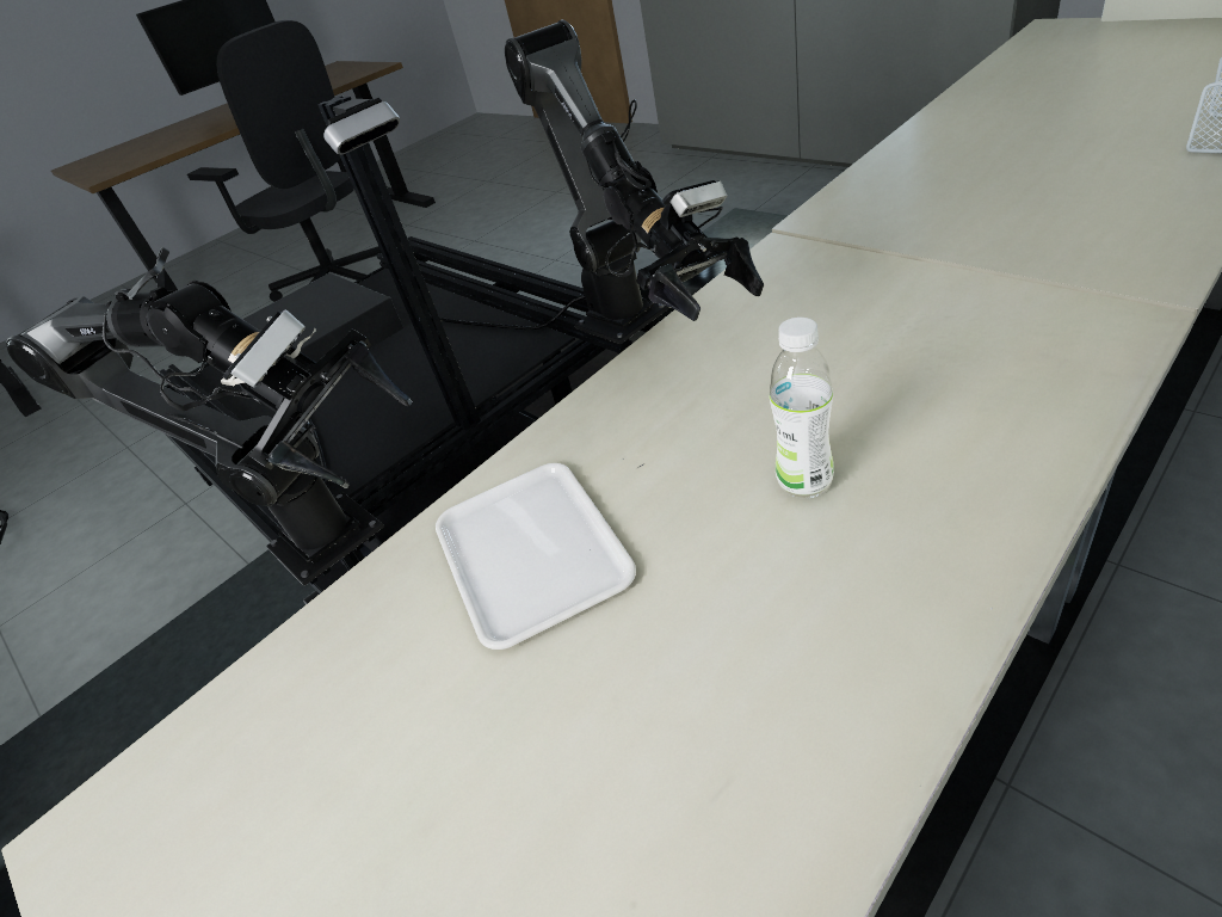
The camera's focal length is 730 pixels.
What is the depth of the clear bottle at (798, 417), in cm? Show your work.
True size ≈ 5.9 cm
Opposite edges: (774, 418), (829, 417)
Size in the image = sqrt((829 - 774)^2 + (418 - 417)^2) = 55 px
Distance from the camera = focal length * true size / size in the image = 730 * 5.9 / 55 = 78.3 cm
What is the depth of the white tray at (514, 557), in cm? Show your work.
True size ≈ 19.6 cm
Opposite edges: (458, 588), (602, 516)
Size in the image = sqrt((602 - 458)^2 + (588 - 516)^2) = 161 px
Distance from the camera = focal length * true size / size in the image = 730 * 19.6 / 161 = 88.9 cm
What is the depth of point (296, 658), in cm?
86.3
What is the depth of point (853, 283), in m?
1.24
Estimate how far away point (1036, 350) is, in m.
1.01
